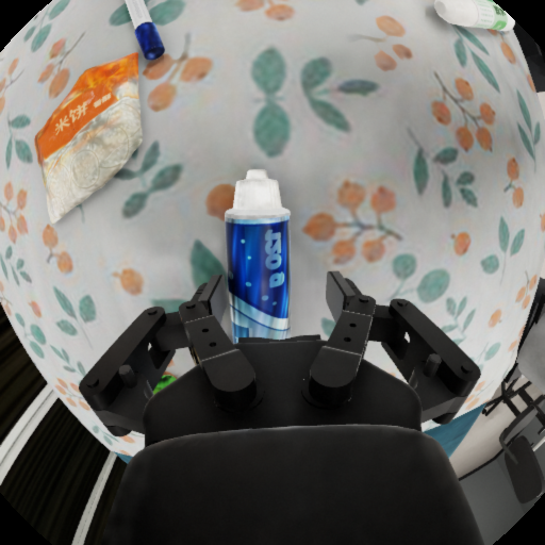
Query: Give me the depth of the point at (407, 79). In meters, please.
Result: It's about 0.116 m away.
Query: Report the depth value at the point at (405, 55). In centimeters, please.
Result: It's 10.8 cm away.
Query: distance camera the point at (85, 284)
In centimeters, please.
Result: Maybe 17.1 cm.
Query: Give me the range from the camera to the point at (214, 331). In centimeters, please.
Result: 8.1 cm, roughly.
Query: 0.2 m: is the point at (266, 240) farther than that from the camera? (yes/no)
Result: no
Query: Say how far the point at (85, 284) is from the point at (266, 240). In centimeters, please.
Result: My estimate is 17.3 cm.
